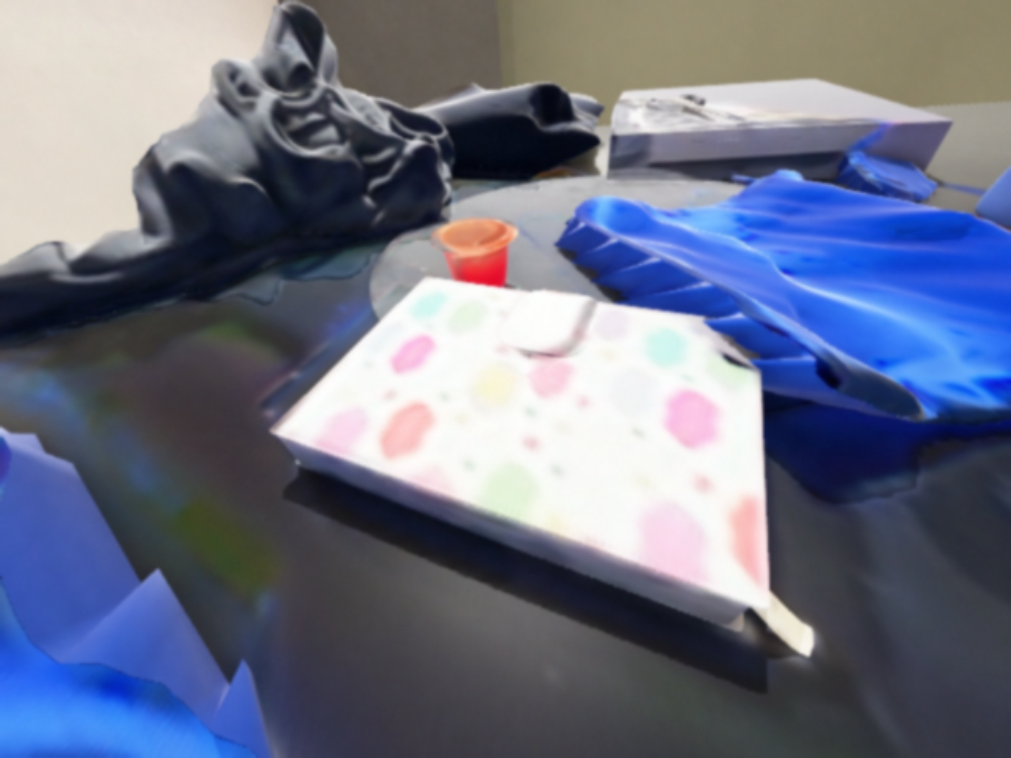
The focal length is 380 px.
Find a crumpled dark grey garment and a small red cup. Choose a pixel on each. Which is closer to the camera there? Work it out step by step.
Crumpled dark grey garment: at (240, 171), depth ~ 27.0 cm
Small red cup: at (460, 242), depth ~ 23.4 cm
Comparison: 23.4 < 27.0
Answer: small red cup
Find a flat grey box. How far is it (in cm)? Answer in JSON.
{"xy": [833, 130], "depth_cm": 31.6}
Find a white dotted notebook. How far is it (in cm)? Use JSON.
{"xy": [509, 405], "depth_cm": 13.1}
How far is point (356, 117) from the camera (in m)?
0.276
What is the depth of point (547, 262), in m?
0.256
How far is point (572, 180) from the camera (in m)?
0.394
